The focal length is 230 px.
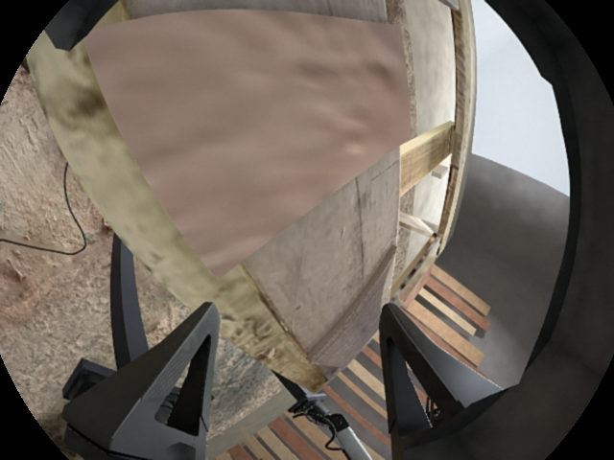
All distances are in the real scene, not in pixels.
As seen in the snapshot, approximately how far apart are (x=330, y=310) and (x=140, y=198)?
0.730 ft

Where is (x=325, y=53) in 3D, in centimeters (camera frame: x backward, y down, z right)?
(-9.8, -9.7, 1.0)

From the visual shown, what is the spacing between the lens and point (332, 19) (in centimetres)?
8.9

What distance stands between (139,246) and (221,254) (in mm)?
44

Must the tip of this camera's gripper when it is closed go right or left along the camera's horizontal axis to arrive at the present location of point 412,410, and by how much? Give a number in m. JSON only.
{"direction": "right", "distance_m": 0.049}

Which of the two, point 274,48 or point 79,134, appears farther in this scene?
point 274,48

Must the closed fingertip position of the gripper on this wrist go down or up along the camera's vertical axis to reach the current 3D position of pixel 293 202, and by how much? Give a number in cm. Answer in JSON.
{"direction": "up", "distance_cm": 5.4}

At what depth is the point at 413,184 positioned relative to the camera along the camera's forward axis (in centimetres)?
34.1

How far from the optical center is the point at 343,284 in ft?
0.799

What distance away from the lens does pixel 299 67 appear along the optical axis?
94 mm

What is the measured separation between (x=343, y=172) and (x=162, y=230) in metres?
0.117

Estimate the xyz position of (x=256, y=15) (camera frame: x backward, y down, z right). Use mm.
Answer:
(-67, -94, -22)

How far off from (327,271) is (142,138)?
180 mm

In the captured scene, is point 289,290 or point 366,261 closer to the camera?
point 289,290

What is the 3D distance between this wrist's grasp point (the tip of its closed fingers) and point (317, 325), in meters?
0.163

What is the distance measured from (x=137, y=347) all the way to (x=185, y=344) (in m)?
0.295

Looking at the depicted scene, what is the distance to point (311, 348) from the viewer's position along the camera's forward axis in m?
0.267

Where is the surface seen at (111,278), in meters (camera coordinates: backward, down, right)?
(-0.342, 0.100, -0.402)

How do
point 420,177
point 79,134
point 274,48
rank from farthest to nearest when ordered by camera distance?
point 420,177
point 274,48
point 79,134

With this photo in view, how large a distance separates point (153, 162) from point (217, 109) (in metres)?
0.034

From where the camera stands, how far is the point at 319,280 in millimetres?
206

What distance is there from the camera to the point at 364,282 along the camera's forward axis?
0.282 meters

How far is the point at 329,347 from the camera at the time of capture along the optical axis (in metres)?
0.283

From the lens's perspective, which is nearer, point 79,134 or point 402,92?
point 79,134

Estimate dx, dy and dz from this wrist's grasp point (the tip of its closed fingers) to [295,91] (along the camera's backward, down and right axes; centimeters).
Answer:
(0.0, -10.7, -0.3)

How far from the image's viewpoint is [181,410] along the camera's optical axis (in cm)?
6.5

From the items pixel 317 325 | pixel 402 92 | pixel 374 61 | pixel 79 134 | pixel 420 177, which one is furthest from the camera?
pixel 420 177
